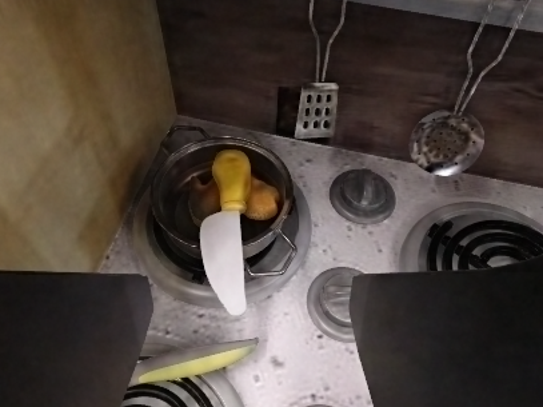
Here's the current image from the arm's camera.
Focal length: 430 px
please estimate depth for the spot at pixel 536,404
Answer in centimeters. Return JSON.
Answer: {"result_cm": 3.8}
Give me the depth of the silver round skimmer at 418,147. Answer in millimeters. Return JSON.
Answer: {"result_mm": 333}
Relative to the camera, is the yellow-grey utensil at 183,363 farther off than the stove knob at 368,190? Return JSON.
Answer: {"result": false}
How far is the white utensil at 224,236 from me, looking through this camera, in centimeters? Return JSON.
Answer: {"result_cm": 26.6}
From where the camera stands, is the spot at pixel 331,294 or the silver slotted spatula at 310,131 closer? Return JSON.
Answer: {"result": "spot at pixel 331,294"}
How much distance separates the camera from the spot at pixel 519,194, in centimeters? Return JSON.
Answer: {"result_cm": 36.0}
